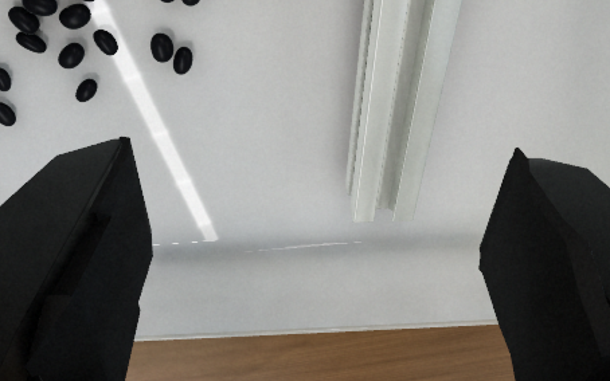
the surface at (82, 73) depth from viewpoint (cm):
16.4
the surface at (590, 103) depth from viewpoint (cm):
18.4
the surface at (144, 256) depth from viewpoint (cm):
8.7
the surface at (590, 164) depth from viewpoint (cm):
20.2
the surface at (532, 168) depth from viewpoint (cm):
8.0
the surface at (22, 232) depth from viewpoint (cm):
6.1
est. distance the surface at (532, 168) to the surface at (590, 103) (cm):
12.3
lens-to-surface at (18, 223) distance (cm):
6.2
